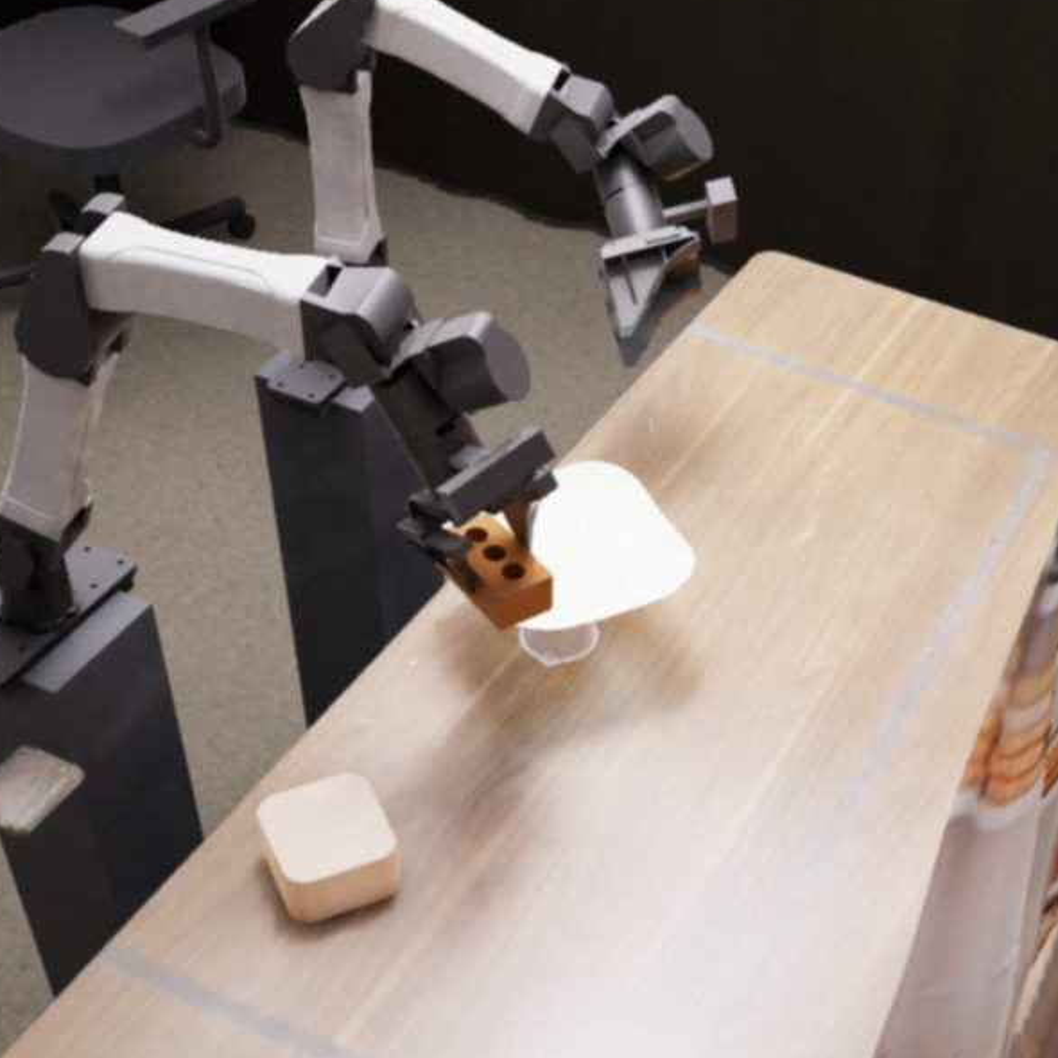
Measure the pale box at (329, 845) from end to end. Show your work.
Real size: about 11.4 cm
Edges: (309, 783), (350, 908)
Size in the image = sqrt((350 - 309)^2 + (908 - 783)^2) = 132 px
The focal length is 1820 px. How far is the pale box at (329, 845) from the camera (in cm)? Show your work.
Depth = focal length * real size / size in the image = 1820 * 11.4 / 132 = 157.2 cm
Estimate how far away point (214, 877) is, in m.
1.530
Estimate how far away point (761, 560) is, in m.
1.876
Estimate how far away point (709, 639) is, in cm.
178.5
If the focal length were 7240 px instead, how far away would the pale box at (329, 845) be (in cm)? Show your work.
Depth = focal length * real size / size in the image = 7240 * 11.4 / 132 = 625.3 cm
